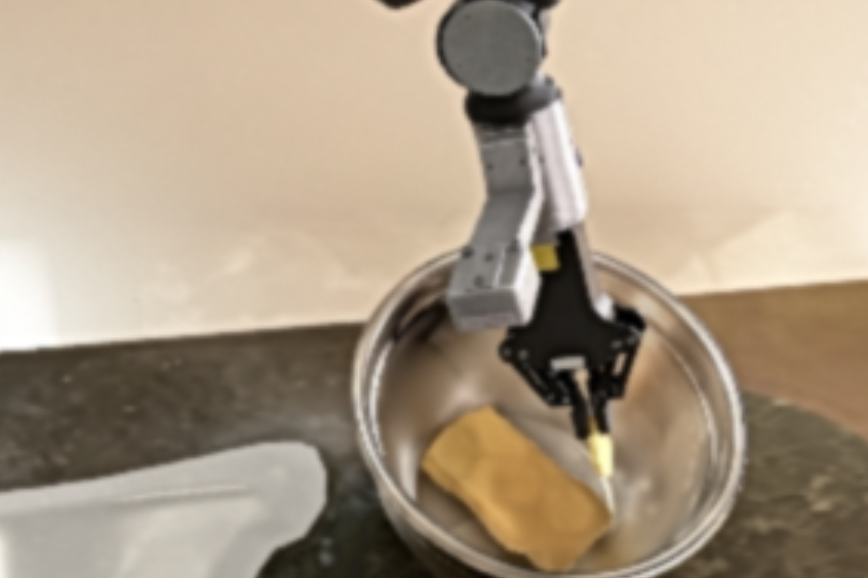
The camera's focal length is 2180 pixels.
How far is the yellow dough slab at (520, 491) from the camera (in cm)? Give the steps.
Real size ≈ 12.4 cm
Opposite edges: (449, 426), (584, 550)
Size in pixels = √((584 - 449)² + (550 - 426)²) = 183 px
Distance = focal length · real size / size in pixels = 2180 · 12.4 / 183 = 147.7 cm
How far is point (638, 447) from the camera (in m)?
1.50
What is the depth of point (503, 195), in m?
1.26
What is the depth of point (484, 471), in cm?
146.9
